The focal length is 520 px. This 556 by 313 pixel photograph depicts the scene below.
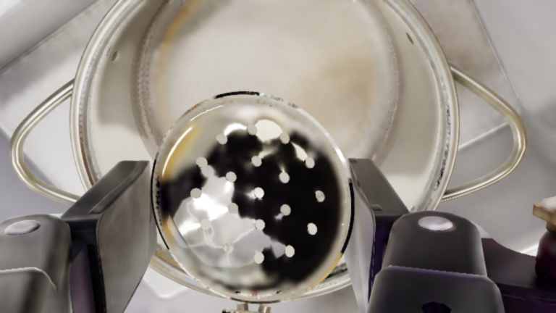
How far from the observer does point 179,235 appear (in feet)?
0.38

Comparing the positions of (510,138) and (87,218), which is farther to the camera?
(510,138)

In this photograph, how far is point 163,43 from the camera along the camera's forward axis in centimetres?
22.1

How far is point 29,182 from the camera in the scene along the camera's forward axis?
18.9 centimetres

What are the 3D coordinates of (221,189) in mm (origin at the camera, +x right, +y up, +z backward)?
(-13, -7, -116)

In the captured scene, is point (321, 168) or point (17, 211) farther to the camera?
point (17, 211)

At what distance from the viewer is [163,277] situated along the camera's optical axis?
0.28 meters

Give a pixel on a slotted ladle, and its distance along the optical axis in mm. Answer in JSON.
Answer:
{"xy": [171, 197], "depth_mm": 116}

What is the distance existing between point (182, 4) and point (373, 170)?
139 mm

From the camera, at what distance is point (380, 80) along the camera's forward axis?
0.23m

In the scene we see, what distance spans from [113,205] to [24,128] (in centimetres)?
11.0

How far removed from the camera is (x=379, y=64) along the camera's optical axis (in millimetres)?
224

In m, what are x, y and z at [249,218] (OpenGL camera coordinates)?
(-0.006, -0.014, -0.115)

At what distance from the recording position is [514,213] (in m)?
0.20

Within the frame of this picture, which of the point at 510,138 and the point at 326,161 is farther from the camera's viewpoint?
the point at 510,138

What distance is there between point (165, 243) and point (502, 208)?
0.471 feet

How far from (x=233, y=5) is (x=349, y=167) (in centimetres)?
12.8

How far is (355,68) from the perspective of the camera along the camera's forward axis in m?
0.23
